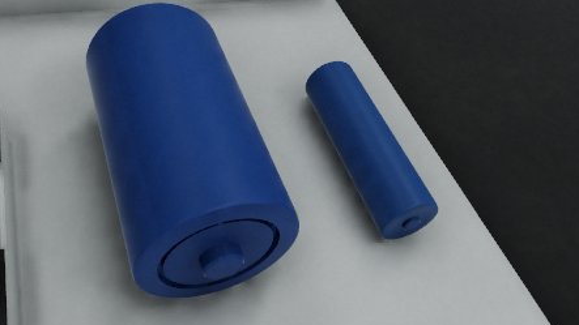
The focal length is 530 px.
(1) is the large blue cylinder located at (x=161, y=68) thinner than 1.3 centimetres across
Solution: no
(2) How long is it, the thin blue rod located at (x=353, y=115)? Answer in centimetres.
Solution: about 5 centimetres
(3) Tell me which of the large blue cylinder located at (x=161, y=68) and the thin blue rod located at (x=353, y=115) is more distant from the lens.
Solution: the thin blue rod
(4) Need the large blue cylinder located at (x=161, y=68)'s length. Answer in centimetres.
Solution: about 6 centimetres
